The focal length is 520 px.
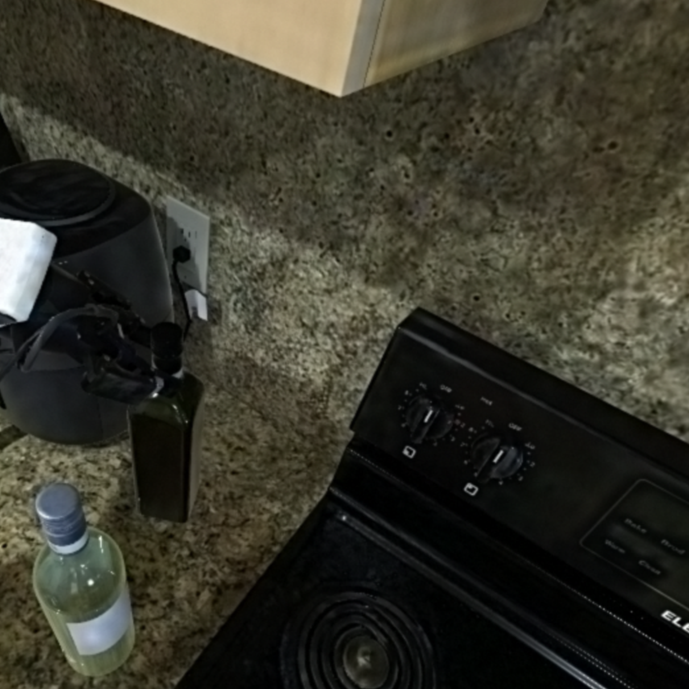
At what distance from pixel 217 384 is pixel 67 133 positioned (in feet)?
1.412

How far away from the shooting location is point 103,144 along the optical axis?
2.350 feet

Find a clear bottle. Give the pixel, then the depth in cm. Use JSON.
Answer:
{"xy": [91, 602], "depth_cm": 39.2}

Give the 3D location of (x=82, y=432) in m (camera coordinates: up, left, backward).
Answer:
(-0.120, 0.361, -0.672)

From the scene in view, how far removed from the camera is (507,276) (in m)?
0.534

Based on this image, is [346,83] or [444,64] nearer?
[346,83]

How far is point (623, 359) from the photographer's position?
0.519m

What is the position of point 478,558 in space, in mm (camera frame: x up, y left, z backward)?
(-258, -158, -626)

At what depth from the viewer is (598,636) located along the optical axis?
1.938ft

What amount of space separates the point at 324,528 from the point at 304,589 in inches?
3.36

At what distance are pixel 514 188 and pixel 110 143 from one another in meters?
0.532

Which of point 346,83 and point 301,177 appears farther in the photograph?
point 301,177

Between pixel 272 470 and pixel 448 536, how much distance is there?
0.272 m

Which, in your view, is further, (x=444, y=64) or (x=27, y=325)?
(x=444, y=64)

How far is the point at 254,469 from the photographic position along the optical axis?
0.760 metres

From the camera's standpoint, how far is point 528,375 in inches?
20.83

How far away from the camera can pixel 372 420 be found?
22.70 inches

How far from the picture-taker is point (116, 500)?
2.183 feet
